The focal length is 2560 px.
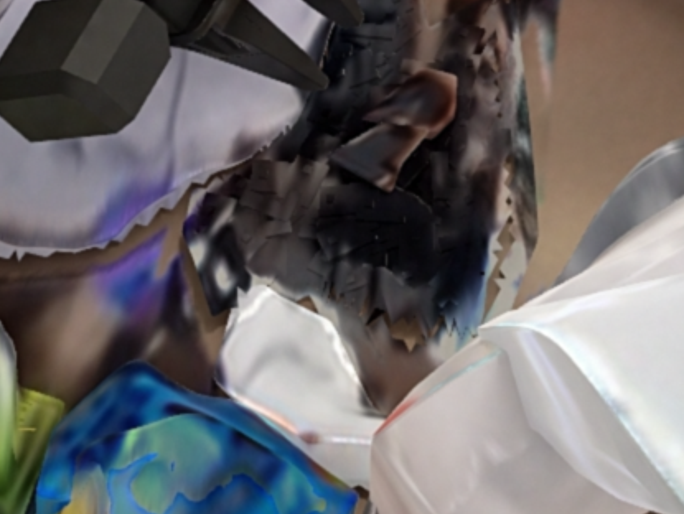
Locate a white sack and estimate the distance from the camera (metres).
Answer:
(520, 506), 0.647 metres

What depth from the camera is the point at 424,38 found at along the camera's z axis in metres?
0.963

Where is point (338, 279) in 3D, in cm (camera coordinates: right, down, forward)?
(-0.1, 0.8, 91.3)

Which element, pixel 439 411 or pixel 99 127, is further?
pixel 99 127

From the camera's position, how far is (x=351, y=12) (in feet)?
2.997

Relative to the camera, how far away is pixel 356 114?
0.944 m

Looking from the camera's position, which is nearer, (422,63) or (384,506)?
(384,506)

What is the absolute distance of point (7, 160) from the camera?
95.3cm

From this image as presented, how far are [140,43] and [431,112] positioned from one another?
0.491ft

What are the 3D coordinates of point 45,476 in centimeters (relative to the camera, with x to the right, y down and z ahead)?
(-10.1, 7.5, 87.7)

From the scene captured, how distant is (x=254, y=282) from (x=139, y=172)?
0.065 metres

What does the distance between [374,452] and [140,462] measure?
207 millimetres

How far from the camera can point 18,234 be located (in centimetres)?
94.3

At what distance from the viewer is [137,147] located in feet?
3.110

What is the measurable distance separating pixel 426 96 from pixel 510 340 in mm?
325

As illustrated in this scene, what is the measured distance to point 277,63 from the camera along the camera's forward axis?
0.891 meters

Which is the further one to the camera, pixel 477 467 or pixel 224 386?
pixel 224 386

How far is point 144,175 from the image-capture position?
94.3 centimetres
